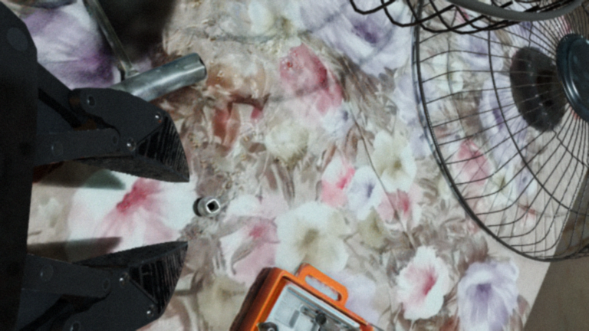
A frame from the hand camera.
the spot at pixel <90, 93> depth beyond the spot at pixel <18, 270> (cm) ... 4.1
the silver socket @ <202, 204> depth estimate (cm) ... 27.6
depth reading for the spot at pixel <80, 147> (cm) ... 10.2
